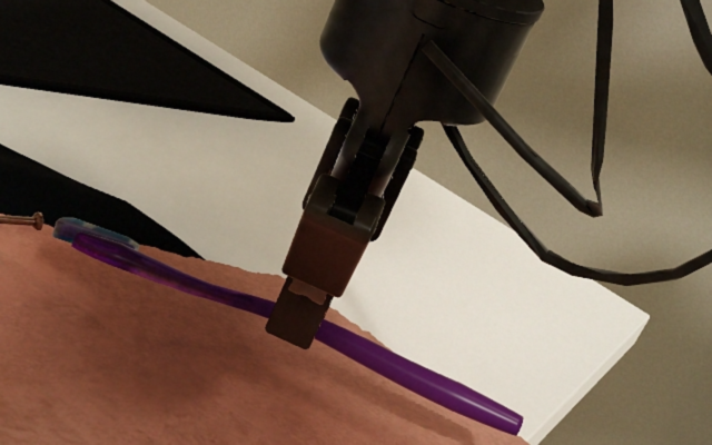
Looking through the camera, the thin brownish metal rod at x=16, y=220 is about 0.585 meters away.
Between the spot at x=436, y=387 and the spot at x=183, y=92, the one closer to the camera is the spot at x=436, y=387.
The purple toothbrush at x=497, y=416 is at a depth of 0.533 meters.
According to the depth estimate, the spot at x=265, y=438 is 0.522 meters from the camera.
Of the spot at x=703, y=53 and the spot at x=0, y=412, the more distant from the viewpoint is the spot at x=0, y=412.
